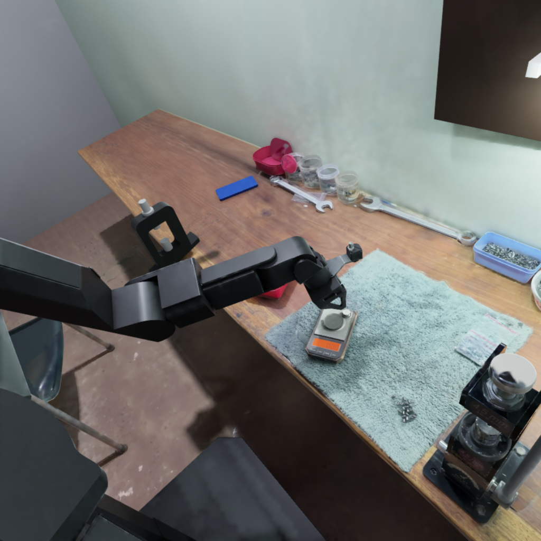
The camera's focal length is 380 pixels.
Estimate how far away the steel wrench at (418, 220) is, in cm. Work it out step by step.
Physical size: about 31.5 cm
Edge pixels: (370, 203), (475, 240)
Size in the image = sqrt((475 - 370)^2 + (240 - 203)^2) = 111 px
Depth = focal length * physical size / size in the image = 380 * 31.5 / 111 = 107.8 cm
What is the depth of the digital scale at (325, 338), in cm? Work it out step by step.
Physical size: about 8.8 cm
Edge pixels: (313, 327), (350, 339)
Size in the image = sqrt((350 - 313)^2 + (339 - 327)^2) = 39 px
Depth = focal length * physical size / size in the image = 380 * 8.8 / 39 = 85.7 cm
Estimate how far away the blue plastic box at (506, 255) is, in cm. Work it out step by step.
Physical size: about 8.4 cm
Edge pixels: (500, 273), (513, 239)
Size in the image = sqrt((513 - 500)^2 + (273 - 239)^2) = 36 px
Depth = focal length * physical size / size in the image = 380 * 8.4 / 36 = 88.7 cm
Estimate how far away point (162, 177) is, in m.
1.609
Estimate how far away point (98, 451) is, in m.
1.630
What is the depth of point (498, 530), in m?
0.576
